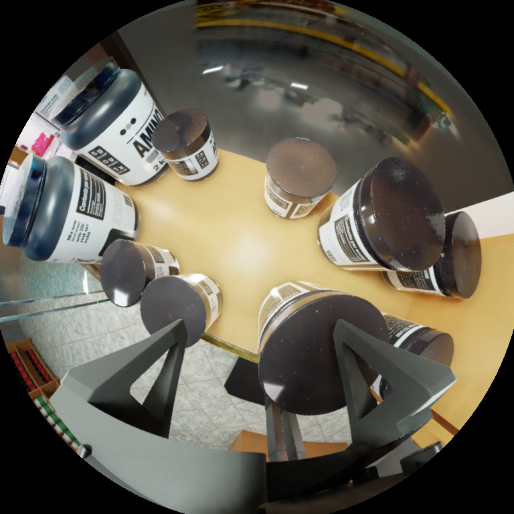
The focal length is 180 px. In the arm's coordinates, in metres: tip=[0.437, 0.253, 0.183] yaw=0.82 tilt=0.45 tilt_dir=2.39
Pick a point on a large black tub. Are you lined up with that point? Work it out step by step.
Large black tub: pixel (336, 238)
Going straight down, the gripper lands at: (259, 289)
Offset right in the image ≈ 0.100 m
Offset up in the image ≈ 0.076 m
Image right, in the arm's axes = (cos(yaw), sin(yaw)) = (cos(0.82), sin(0.82)) = (0.682, 0.731)
Image up, in the arm's axes = (-sin(yaw), cos(yaw)) = (-0.731, 0.682)
Move = offset right * image right + offset up * image up = 0.100 * (0.682, 0.731) + 0.076 * (-0.731, 0.682) = (0.013, 0.125) m
Target = tip + move = (0.437, 0.253) + (0.013, 0.125) = (0.450, 0.378) m
Distance to move = sqrt(0.013^2 + 0.125^2) = 0.126 m
Lined up (within 0.02 m)? 0.126 >= 0.02, so no
